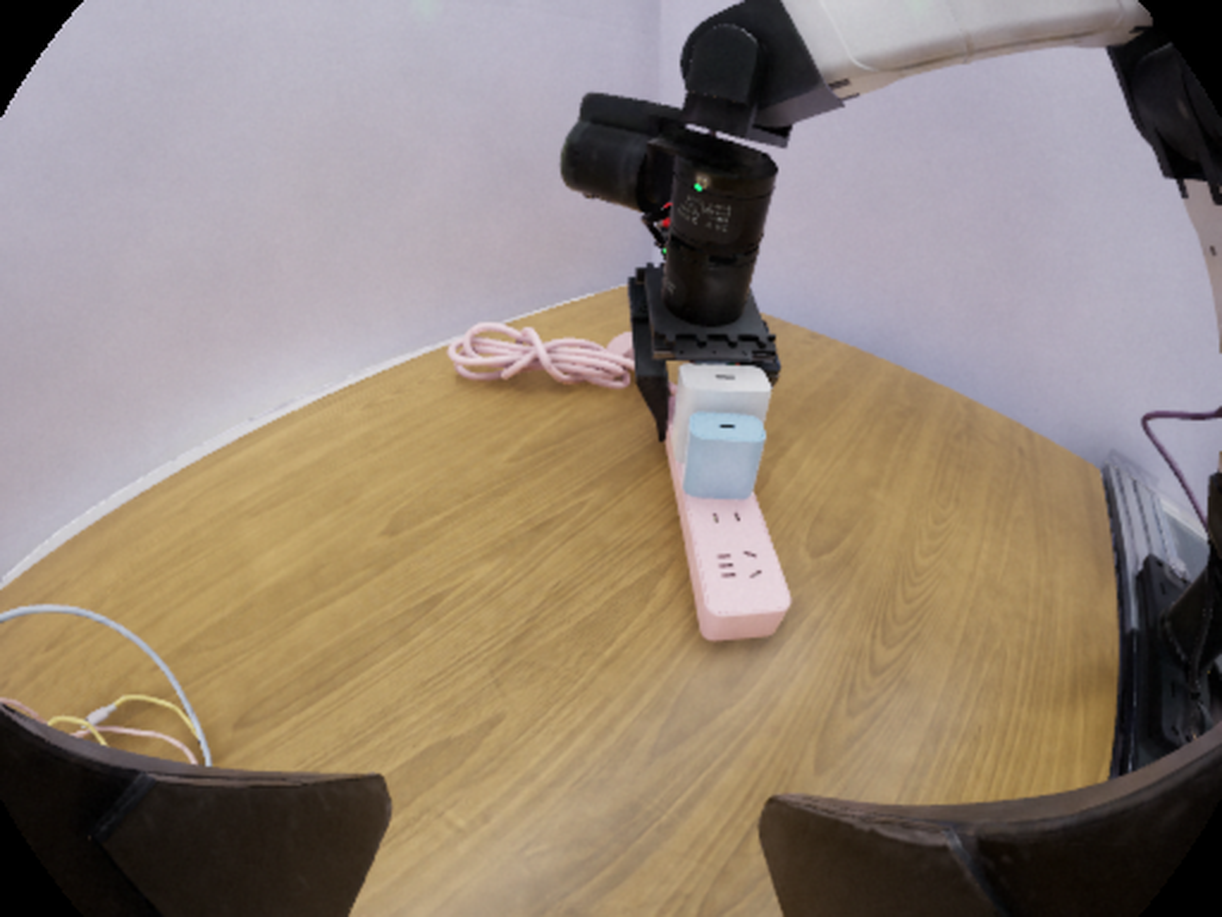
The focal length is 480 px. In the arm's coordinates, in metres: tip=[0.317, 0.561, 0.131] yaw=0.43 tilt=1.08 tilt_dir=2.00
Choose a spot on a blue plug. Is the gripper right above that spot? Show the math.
Blue plug: pixel (724, 438)
Where the gripper would land: (591, 853)
Error right in the image ≈ 0.068 m
Error up in the image ≈ 0.188 m
Image right, in the arm's axes = (cos(yaw), sin(yaw)) = (cos(0.43), sin(0.43)) = (0.909, 0.417)
Image up, in the arm's axes = (-sin(yaw), cos(yaw)) = (-0.417, 0.909)
Move = error right × image right + error up × image up = 0.068 × (0.909, 0.417) + 0.188 × (-0.417, 0.909) = (-0.017, 0.199) m
Goal = tip + move = (0.317, 0.561) + (-0.017, 0.199) = (0.300, 0.760) m
Distance to move = √((-0.017)² + 0.199²) = 0.200 m
Lined up (within 0.02 m)? 0.200 ≥ 0.02, so no
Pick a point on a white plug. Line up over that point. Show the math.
White plug: pixel (700, 385)
Where the gripper would land: (591, 853)
Error right in the image ≈ 0.057 m
Error up in the image ≈ 0.221 m
Image right, in the arm's axes = (cos(yaw), sin(yaw)) = (cos(0.43), sin(0.43)) = (0.909, 0.417)
Image up, in the arm's axes = (-sin(yaw), cos(yaw)) = (-0.417, 0.909)
Move = error right × image right + error up × image up = 0.057 × (0.909, 0.417) + 0.221 × (-0.417, 0.909) = (-0.040, 0.225) m
Goal = tip + move = (0.317, 0.561) + (-0.040, 0.225) = (0.277, 0.786) m
Distance to move = √((-0.040)² + 0.225²) = 0.229 m
Already lined up (within 0.02 m)? 0.229 ≥ 0.02, so no
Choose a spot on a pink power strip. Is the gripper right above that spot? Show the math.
Pink power strip: pixel (745, 586)
Where the gripper would land: (591, 853)
Error right in the image ≈ 0.074 m
Error up in the image ≈ 0.121 m
Image right, in the arm's axes = (cos(yaw), sin(yaw)) = (cos(0.43), sin(0.43)) = (0.909, 0.417)
Image up, in the arm's axes = (-sin(yaw), cos(yaw)) = (-0.417, 0.909)
Move = error right × image right + error up × image up = 0.074 × (0.909, 0.417) + 0.121 × (-0.417, 0.909) = (0.017, 0.141) m
Goal = tip + move = (0.317, 0.561) + (0.017, 0.141) = (0.334, 0.702) m
Distance to move = √(0.017² + 0.141²) = 0.142 m
Lined up (within 0.02 m)? 0.142 ≥ 0.02, so no
